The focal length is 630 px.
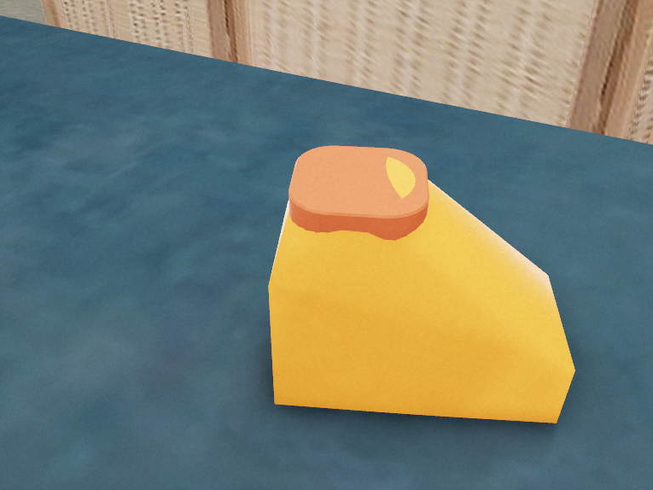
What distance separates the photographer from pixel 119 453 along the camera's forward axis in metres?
0.13

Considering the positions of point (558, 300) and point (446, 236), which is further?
point (558, 300)

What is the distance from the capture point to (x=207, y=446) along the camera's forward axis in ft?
0.44

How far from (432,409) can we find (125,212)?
121mm

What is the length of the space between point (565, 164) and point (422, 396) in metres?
0.14

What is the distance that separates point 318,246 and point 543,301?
0.06 m

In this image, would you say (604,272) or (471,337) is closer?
(471,337)

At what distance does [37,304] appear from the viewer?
17.1 centimetres

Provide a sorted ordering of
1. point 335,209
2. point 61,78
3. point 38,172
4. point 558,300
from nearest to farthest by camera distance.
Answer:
point 335,209 → point 558,300 → point 38,172 → point 61,78

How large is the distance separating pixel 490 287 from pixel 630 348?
58 mm

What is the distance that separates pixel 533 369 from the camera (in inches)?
5.16

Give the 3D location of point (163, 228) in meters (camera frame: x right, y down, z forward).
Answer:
(-0.052, -0.005, 0.201)

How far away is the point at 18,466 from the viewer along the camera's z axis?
131mm

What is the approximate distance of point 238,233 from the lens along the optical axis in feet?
0.65

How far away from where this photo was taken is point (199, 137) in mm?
252

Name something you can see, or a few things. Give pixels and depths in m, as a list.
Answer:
- yellow toy block (385, 306): 0.124 m

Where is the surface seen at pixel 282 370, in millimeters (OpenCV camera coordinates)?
(-9, 27, 137)

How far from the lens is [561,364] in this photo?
0.13 m
